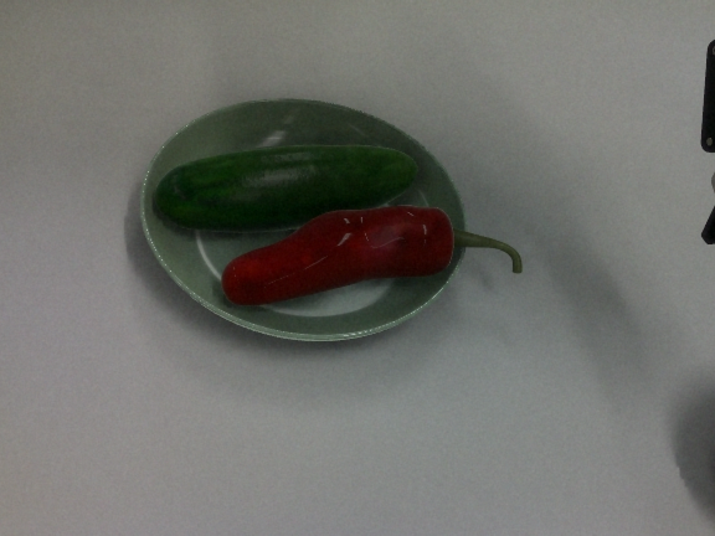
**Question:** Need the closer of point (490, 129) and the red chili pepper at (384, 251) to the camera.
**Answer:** the red chili pepper at (384, 251)

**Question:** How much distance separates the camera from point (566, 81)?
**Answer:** approximately 69.3cm

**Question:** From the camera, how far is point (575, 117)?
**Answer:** approximately 66.1cm

